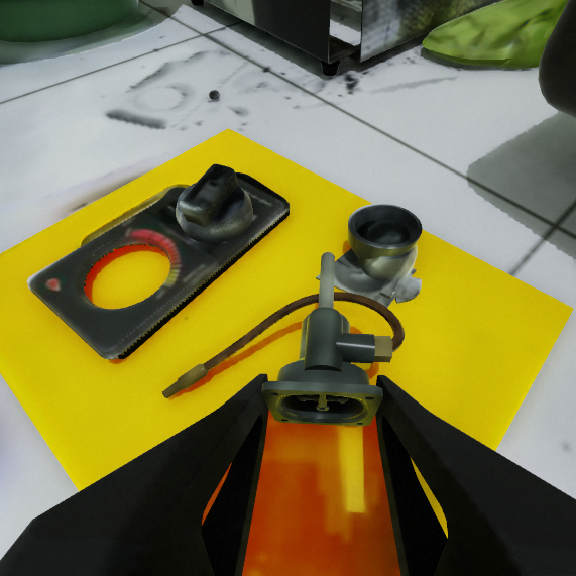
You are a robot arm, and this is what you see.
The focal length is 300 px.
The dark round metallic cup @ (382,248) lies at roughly 148 mm from the camera.
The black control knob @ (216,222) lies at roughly 166 mm from the camera.
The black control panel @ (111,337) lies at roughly 144 mm from the camera.
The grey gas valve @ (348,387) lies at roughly 89 mm from the camera.
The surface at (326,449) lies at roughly 117 mm from the camera.
